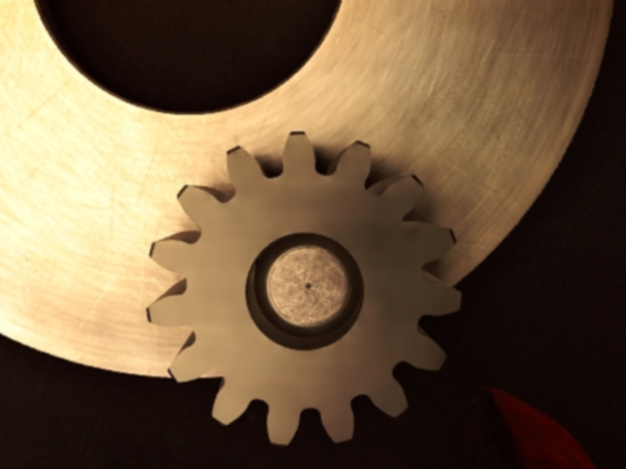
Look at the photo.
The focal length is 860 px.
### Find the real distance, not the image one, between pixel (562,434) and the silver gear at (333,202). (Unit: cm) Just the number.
4.5

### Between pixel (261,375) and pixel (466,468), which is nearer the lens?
pixel (466,468)

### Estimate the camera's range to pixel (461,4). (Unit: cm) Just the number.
13.7

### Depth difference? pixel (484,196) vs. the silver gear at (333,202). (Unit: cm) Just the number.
2.6

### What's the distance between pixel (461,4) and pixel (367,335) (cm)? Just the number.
5.8

